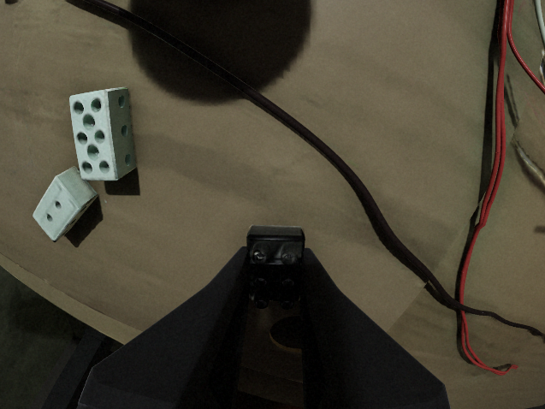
A straight line from the white block at (74, 197) to the dark wire at (272, 105) would be 10 centimetres long.
Between the white cable at (542, 36) and the spot at pixel (33, 174), the one that comes first in depth is the white cable at (542, 36).
The estimated depth of the black terminal block at (282, 264) from the camera is 10 centimetres.
Comparing the dark wire at (272, 105) and the spot at pixel (213, 240), the smaller distance from the camera belongs to the dark wire at (272, 105).
A string stretched from the spot at pixel (315, 154) to the white cable at (542, 36) would measure 14 centimetres.
The distance between the lens and the red wire at (466, 259) is 13 centimetres.
From where the picture was taken, the white block at (74, 197) is about 11 centimetres away.
